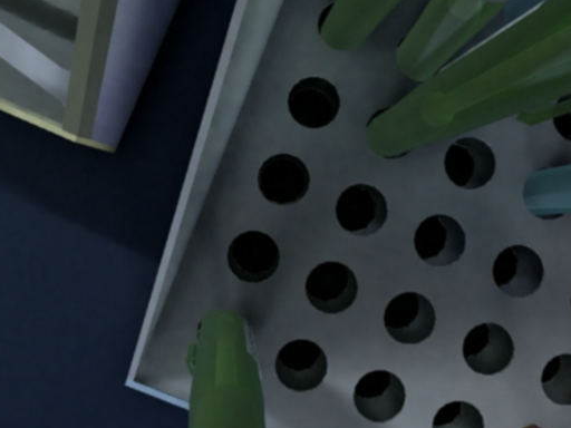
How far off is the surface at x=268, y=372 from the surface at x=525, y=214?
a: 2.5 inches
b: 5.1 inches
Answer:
a: 2.5 inches
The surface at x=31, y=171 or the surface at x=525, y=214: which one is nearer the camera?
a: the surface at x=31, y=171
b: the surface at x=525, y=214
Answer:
b: the surface at x=525, y=214
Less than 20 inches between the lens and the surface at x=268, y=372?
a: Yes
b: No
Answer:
a: Yes
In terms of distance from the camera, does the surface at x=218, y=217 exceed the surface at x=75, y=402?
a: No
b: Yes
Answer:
a: No
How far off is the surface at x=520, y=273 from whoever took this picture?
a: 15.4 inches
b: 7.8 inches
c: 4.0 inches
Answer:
b: 7.8 inches
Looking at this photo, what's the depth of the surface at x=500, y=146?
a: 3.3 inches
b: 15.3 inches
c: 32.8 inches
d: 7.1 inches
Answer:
d: 7.1 inches
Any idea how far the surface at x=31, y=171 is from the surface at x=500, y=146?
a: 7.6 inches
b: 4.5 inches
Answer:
b: 4.5 inches
